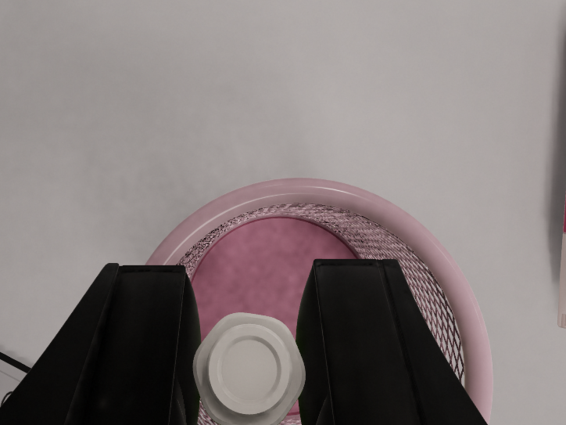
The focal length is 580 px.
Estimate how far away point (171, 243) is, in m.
0.14
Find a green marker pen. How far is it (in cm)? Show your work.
Position in the image: (233, 357)
Edges: (193, 370), (304, 370)
Apparent size = 304 - 193 = 111 px
Real size: about 1.4 cm
Distance from the camera = focal length * real size / apparent size = 580 * 1.4 / 111 = 7.3 cm
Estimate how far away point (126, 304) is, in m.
0.08
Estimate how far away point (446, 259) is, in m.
0.14
